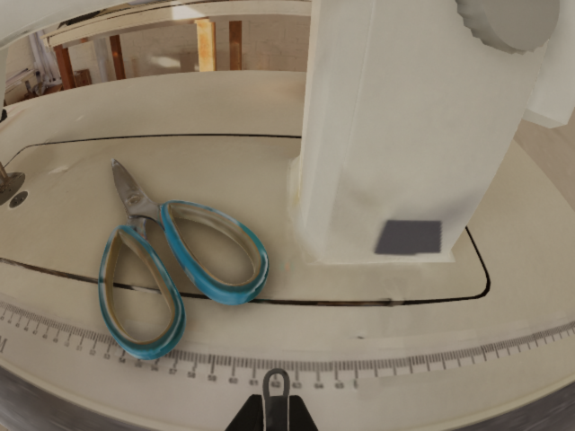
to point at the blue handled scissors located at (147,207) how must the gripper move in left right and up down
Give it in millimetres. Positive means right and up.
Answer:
(-96, 40)
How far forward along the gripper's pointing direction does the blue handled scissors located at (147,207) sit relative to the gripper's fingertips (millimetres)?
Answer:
124
